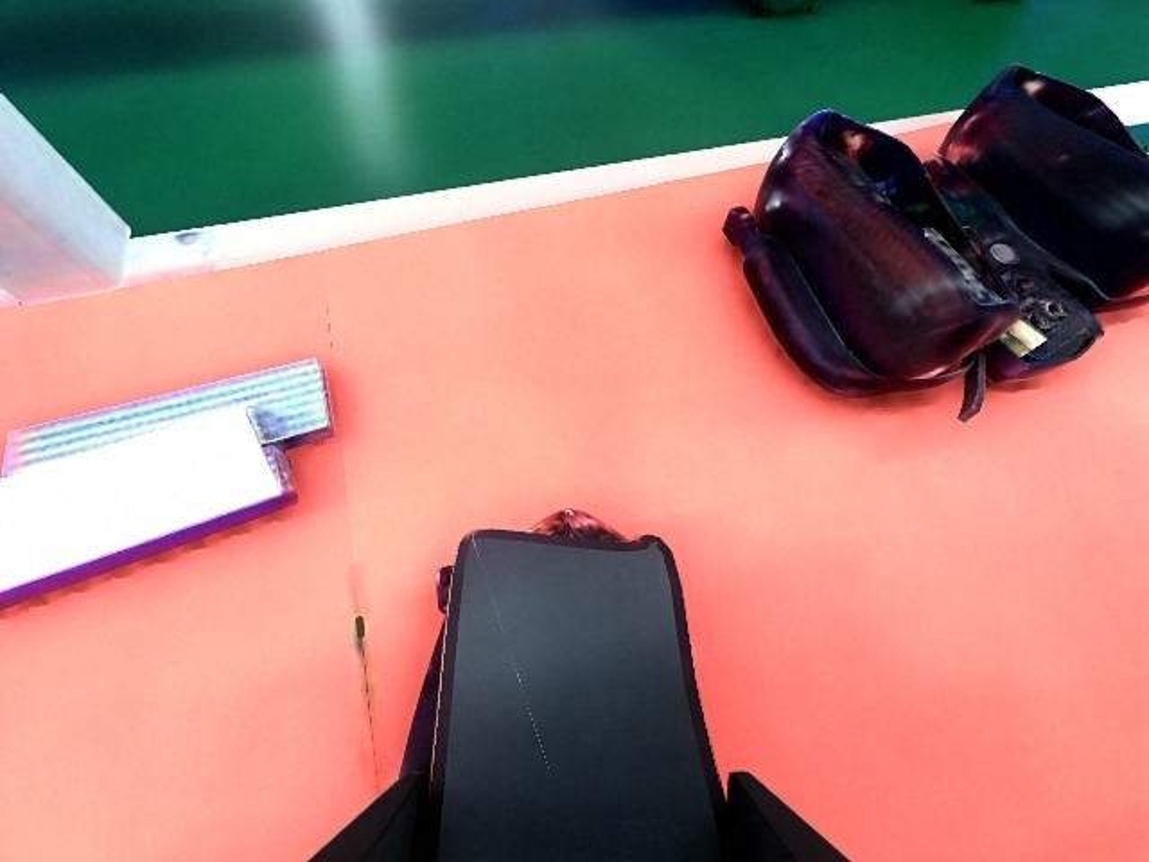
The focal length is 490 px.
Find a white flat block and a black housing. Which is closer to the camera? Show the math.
White flat block: at (203, 462), depth ≈ 14.3 cm
Black housing: at (846, 316), depth ≈ 16.8 cm
Depths: 14.3 < 16.8
Closer to the camera: white flat block
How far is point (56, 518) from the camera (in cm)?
13.4
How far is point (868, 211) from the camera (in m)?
0.163
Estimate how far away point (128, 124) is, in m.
0.260
